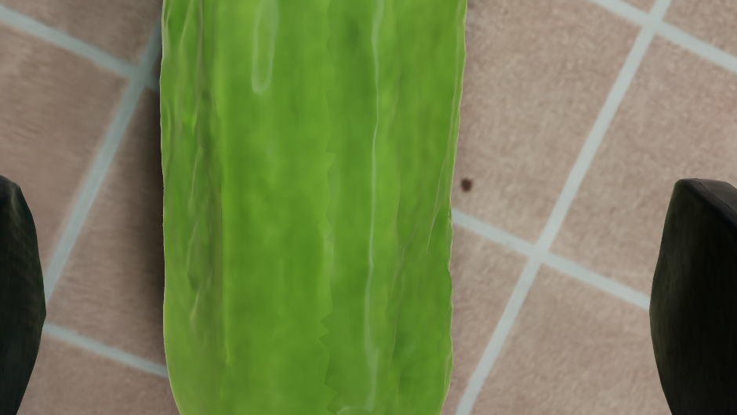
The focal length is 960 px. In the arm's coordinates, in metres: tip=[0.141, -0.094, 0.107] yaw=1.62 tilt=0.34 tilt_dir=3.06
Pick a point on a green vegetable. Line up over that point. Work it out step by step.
Green vegetable: pixel (323, 173)
Spot straight below the gripper: (360, 226)
Error right in the image ≈ -0.006 m
Error up in the image ≈ 0.006 m
Image right, in the arm's axes = (cos(yaw), sin(yaw)) = (cos(1.62), sin(1.62)) = (-0.049, 0.999)
Image up, in the arm's axes = (-sin(yaw), cos(yaw)) = (-0.999, -0.049)
Move = error right × image right + error up × image up = -0.006 × (-0.049, 0.999) + 0.006 × (-0.999, -0.049) = (-0.006, -0.006) m
Goal = tip + move = (0.141, -0.094) + (-0.006, -0.006) = (0.135, -0.100) m
Distance to move = √((-0.006)² + (-0.006)²) = 0.008 m
Lined up before the move (within 0.02 m)? 0.008 < 0.02, so yes
